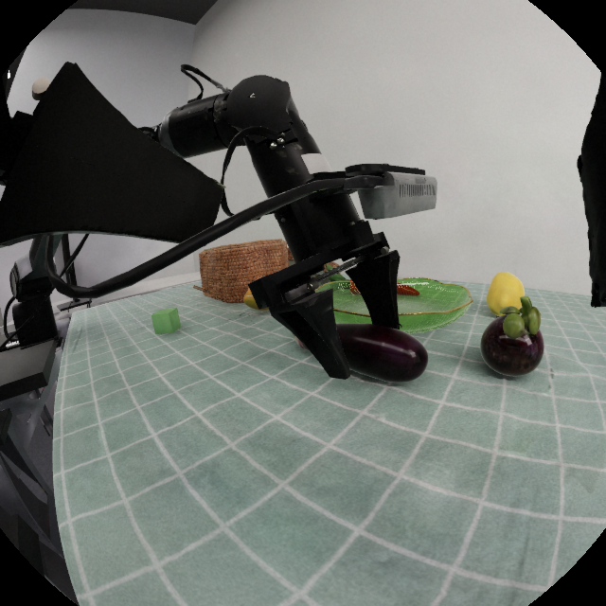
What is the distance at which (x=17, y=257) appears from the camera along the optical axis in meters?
0.76

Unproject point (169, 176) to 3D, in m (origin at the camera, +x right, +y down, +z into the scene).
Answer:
(-0.041, -0.039, 0.066)

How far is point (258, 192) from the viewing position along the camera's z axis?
104.9 cm

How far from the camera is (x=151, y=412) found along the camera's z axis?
6.86 inches

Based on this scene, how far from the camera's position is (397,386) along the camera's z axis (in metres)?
0.19

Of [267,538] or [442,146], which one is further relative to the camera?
[442,146]

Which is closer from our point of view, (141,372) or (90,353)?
(141,372)

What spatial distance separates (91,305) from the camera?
74.1cm

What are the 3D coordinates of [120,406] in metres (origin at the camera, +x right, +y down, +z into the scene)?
(-0.163, 0.092, 0.179)

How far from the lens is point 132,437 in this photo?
142mm

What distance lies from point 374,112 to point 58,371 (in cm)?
101.8

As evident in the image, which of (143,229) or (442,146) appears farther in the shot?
(442,146)

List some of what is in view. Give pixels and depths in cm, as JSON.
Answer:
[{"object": "green block", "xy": [164, 319], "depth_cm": 36.6}, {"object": "purple eggplant", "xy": [395, 363], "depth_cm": 18.0}, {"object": "dark purple mangosteen", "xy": [520, 351], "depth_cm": 15.0}]

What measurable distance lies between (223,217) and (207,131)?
1173mm

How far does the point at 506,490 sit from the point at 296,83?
1.18 meters

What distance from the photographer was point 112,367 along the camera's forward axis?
253 millimetres

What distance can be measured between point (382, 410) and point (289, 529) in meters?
0.11

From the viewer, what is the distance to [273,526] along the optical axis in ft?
0.29
